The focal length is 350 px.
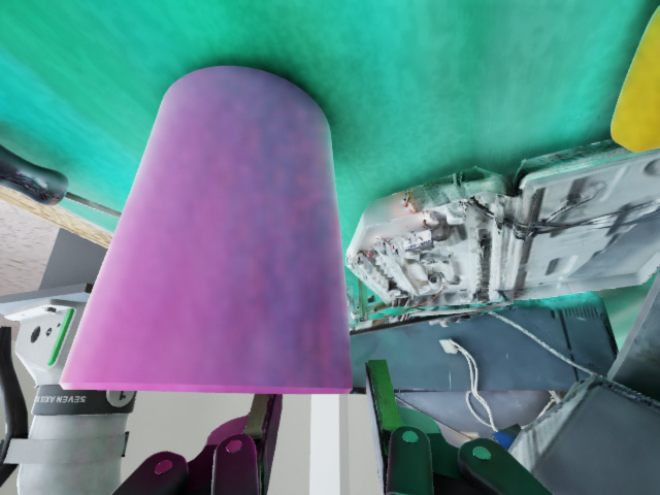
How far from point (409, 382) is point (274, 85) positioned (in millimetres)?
520

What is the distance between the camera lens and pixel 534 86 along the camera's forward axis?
17.2cm

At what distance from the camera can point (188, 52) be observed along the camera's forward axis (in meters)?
0.158

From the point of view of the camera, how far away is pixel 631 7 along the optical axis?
13.6 cm

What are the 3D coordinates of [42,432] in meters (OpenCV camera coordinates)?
(-0.354, 0.228, 0.432)

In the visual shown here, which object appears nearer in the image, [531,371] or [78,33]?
[78,33]

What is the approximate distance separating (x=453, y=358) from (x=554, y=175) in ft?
1.292

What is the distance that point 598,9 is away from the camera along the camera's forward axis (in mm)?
137

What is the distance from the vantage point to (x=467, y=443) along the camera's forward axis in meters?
0.101

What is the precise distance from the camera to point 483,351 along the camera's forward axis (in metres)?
0.509

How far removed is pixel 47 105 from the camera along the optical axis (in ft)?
0.623

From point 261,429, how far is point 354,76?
15.2 cm

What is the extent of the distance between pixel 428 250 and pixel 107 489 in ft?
1.673

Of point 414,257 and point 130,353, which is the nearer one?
point 130,353

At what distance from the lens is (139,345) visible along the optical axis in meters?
0.097

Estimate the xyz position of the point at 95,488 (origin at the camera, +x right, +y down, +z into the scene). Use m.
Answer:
(-0.292, 0.300, 0.436)

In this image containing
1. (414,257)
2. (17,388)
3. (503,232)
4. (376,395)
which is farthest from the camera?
(17,388)
